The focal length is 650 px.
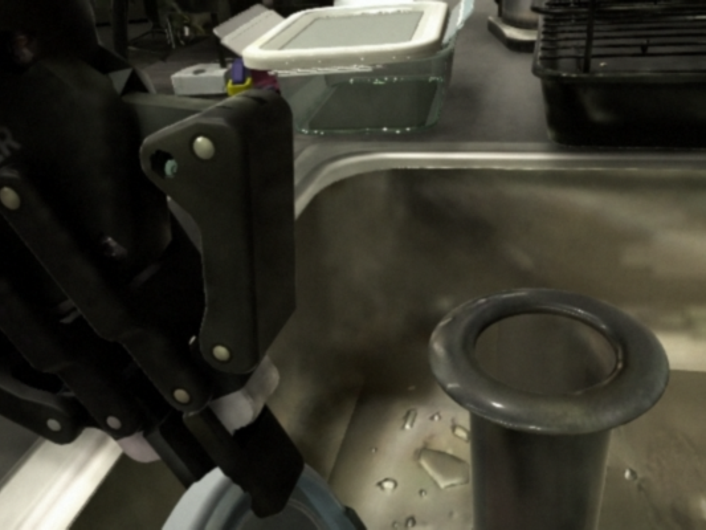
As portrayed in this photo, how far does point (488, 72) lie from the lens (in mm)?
588

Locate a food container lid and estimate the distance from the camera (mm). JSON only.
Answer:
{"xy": [285, 44], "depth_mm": 456}

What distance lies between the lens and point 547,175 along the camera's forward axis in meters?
0.378

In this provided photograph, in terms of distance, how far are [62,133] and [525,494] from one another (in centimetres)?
19.4

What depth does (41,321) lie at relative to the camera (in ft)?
0.510

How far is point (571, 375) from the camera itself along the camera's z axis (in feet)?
0.858

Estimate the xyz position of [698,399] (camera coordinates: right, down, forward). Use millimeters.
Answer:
(203, 79, 373)

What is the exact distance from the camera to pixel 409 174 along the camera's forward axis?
0.399m

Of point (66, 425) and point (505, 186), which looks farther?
point (505, 186)

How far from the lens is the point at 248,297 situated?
0.454 ft

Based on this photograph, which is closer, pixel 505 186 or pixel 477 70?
pixel 505 186

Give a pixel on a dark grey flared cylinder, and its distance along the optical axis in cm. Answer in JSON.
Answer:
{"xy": [498, 345], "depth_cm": 25.9}

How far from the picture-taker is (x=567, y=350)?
0.845 ft

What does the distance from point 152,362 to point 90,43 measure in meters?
0.072

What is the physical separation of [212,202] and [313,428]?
26.8 centimetres

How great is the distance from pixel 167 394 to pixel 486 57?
0.564 meters

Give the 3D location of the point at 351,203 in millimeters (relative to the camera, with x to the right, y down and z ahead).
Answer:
(-1, -38, 403)

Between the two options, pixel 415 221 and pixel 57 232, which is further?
pixel 415 221

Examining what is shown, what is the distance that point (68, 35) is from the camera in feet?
0.444
